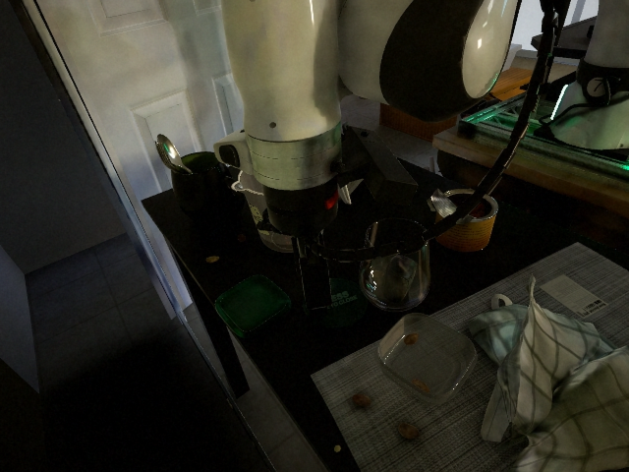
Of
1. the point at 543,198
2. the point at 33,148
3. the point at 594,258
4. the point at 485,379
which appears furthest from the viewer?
the point at 33,148

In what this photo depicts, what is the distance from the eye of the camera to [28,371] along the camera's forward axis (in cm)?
127.4

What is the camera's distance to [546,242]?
552mm

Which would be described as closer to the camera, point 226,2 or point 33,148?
point 226,2

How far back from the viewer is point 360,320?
46.3cm

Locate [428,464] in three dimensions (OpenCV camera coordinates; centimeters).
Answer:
(10.5, 20.9, 33.3)

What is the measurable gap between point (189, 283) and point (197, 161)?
317 mm

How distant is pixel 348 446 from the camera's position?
1.152ft

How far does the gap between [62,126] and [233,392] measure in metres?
1.388

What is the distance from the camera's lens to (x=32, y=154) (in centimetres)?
160.5

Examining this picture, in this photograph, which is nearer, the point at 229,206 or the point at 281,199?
the point at 281,199

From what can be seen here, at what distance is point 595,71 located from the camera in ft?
2.088

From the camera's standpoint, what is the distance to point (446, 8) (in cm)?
23.0

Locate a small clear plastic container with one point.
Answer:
(438, 361)

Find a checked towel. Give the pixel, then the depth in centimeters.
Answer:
(574, 390), 33.5 centimeters

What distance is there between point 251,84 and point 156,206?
0.535 m

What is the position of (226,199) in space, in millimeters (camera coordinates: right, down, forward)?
(-153, -64, 635)

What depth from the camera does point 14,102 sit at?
148.8 centimetres

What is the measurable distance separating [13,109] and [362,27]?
179.9 cm
